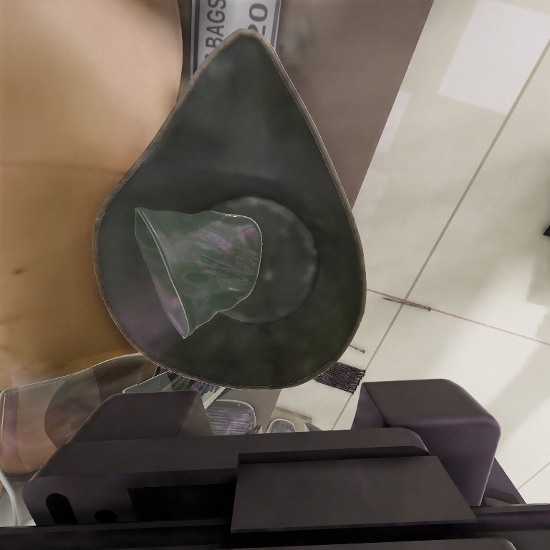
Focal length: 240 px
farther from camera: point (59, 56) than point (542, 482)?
No.
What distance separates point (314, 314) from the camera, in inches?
11.3 inches.
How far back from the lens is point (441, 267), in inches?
13.5 inches.
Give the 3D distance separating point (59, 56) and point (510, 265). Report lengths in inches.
20.6 inches.
